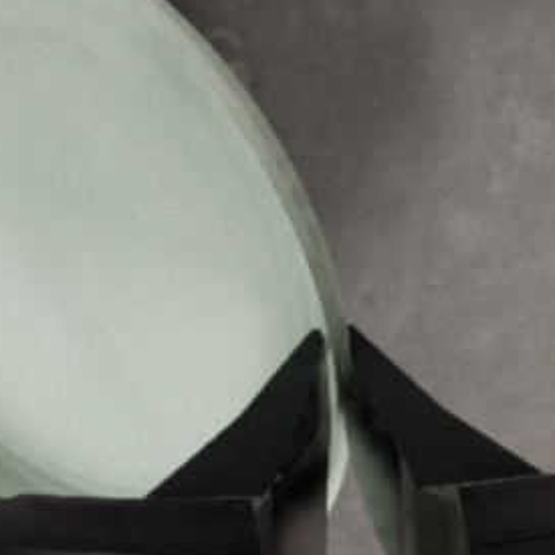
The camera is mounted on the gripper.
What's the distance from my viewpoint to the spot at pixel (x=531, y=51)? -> Approx. 15.9 centimetres
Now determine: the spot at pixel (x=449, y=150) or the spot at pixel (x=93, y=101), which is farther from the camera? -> The spot at pixel (x=449, y=150)
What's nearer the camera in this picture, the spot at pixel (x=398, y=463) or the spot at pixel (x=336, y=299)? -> The spot at pixel (x=398, y=463)
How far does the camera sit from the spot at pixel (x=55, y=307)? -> Approx. 17.3 centimetres
